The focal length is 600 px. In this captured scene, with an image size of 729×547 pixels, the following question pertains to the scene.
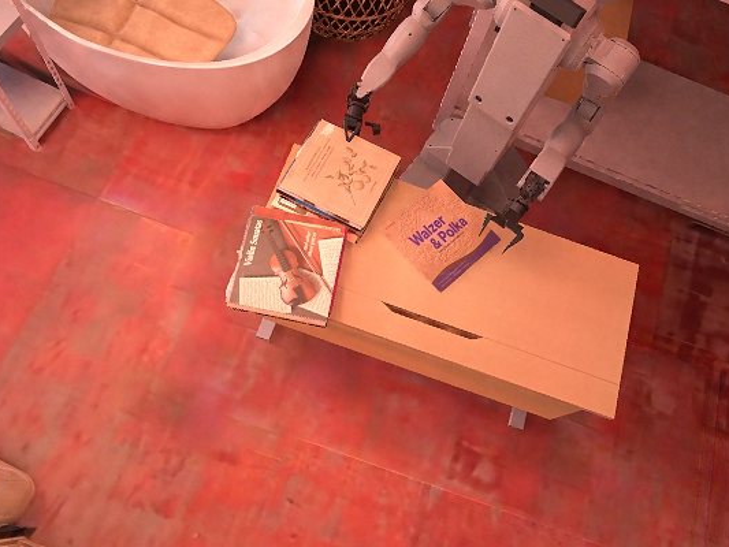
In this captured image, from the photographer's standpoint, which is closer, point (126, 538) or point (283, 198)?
point (283, 198)

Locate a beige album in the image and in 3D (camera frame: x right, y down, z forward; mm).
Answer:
(333, 163), at (-109, -382, 2081)

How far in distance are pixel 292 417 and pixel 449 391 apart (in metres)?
0.705

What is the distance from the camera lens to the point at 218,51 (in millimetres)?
2944

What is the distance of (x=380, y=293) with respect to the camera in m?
2.008

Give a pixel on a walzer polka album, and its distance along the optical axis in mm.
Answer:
(438, 216), 2133 mm

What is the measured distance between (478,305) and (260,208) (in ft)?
2.627

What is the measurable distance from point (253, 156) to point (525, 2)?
1718 mm

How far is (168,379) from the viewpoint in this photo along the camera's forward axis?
255.2cm

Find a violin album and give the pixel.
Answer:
(292,263)

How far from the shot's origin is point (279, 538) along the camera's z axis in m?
2.391

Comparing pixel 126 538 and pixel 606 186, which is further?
pixel 606 186

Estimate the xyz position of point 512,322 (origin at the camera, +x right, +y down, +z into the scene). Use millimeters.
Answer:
(499, 164, 2031)

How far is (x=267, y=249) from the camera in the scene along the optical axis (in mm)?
1945

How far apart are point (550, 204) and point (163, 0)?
218.4 centimetres

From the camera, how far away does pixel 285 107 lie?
10.186ft

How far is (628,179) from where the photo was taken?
299.2 centimetres

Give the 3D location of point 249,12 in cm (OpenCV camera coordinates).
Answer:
(-59.1, -133.8, 308.3)

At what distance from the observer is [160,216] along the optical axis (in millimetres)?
2807

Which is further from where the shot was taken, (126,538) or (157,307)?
(157,307)

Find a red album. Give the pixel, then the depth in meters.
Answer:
[337,226], 2.010 meters
